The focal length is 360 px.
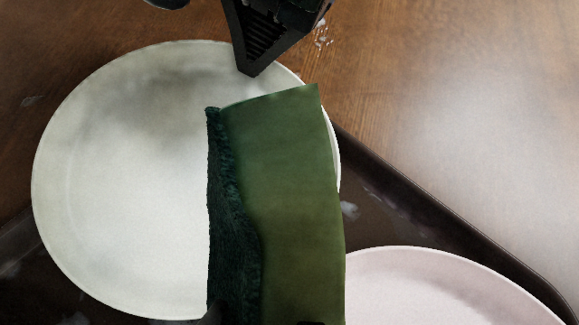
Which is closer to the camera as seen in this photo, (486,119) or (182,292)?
(182,292)

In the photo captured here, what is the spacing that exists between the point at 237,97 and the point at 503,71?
0.226m

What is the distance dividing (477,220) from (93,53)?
1.083ft

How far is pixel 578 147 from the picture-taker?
271mm

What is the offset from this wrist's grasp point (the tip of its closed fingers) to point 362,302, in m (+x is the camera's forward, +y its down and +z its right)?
(0.117, 0.041, 0.050)

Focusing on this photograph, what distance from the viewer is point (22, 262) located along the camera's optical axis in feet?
0.730

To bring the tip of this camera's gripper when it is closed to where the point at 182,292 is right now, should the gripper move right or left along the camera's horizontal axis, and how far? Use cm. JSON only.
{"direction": "left", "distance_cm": 5.6}

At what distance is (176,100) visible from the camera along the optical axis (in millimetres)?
259

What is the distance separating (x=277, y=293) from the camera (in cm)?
7.9

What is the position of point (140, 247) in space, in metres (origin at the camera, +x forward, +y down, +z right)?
(0.218, 0.052, -0.090)

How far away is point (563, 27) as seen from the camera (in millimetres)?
332

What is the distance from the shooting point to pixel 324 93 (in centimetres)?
29.2

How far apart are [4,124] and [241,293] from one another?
11.32 inches

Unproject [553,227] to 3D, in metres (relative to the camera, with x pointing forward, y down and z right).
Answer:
(0.241, 0.043, 0.177)

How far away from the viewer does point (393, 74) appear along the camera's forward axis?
0.302 m

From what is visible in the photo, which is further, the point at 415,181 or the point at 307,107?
the point at 415,181

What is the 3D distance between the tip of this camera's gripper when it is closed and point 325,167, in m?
0.045

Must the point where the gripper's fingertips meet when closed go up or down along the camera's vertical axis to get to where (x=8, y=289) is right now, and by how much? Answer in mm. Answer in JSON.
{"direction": "down", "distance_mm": 34}

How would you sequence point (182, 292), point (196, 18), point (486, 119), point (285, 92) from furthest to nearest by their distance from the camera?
point (196, 18)
point (486, 119)
point (182, 292)
point (285, 92)

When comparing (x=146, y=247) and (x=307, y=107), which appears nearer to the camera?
(x=307, y=107)

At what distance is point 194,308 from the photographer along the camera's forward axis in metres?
0.200

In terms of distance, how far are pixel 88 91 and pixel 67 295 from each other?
0.424ft

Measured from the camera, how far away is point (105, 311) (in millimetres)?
210

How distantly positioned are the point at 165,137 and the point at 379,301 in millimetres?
174

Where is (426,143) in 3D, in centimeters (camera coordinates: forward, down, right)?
(27.1, -1.5, 10.3)

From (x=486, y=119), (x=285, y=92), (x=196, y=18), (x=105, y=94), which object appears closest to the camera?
(x=285, y=92)

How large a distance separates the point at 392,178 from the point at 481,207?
0.067m
